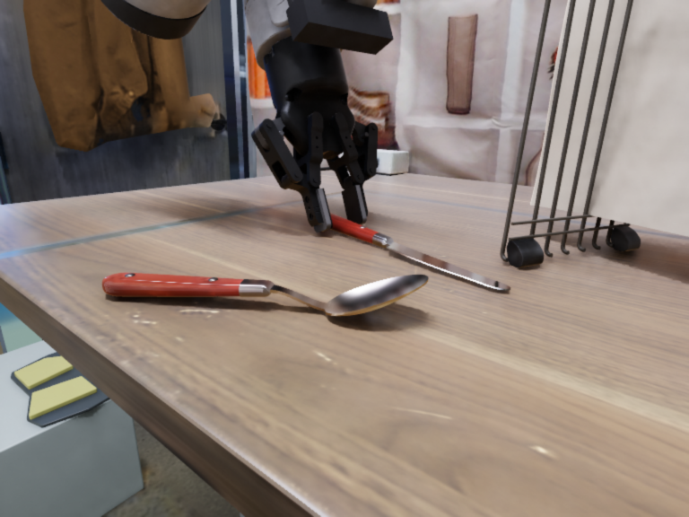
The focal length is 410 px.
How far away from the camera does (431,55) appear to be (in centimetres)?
78.1

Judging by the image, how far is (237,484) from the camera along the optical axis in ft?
0.447

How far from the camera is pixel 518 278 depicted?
293 millimetres

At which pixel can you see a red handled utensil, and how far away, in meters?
(347,224), 0.381 meters

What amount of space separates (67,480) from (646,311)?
119.6 cm

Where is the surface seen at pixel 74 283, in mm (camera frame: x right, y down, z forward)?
(-171, 16, 262)

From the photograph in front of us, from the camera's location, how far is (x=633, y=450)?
0.457 ft

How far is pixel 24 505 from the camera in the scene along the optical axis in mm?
901

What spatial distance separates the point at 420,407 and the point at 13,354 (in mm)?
1420

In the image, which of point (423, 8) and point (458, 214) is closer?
point (458, 214)

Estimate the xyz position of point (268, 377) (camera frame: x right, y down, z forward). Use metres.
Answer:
(-0.032, 0.050, 0.173)

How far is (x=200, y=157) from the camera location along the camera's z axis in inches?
78.79

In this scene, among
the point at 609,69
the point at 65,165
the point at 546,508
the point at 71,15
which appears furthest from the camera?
the point at 65,165

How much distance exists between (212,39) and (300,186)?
6.247 ft

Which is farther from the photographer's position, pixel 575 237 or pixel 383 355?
pixel 575 237

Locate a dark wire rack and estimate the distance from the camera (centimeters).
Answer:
[527, 257], 30.9 centimeters

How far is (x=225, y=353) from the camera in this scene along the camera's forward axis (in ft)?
0.621

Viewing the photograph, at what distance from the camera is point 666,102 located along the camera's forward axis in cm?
29.5

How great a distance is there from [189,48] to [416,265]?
1944 millimetres
